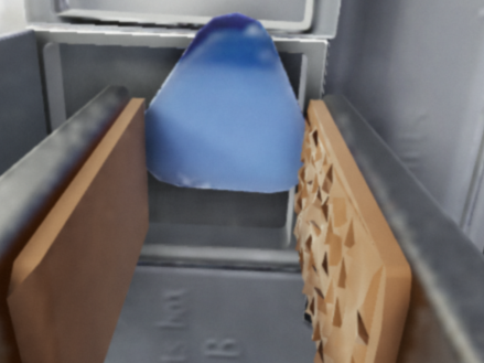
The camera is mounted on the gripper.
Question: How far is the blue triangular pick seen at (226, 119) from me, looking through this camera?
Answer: 0.081 m.

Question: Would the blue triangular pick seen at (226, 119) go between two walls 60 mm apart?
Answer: Yep.

